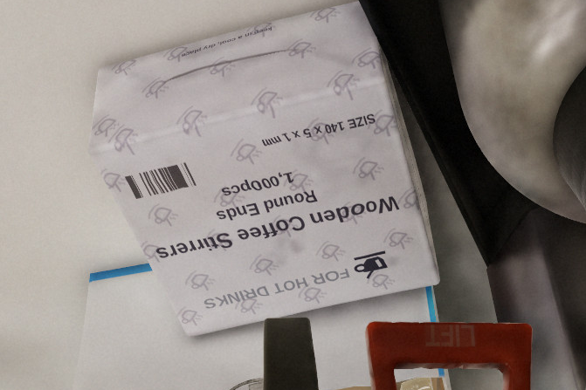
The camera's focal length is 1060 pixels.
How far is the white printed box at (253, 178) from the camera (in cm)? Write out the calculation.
Real span ≈ 14.6 cm
Edge pixels: (122, 213), (409, 138)
Apparent span = √((409 − 122)² + (213 − 138)²) = 297 px
Distance from the camera = focal length × real span / apparent span = 1060 × 14.6 / 297 = 52.1 cm
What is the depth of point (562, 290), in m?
0.514
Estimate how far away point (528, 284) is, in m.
0.540
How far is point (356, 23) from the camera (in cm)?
50.4
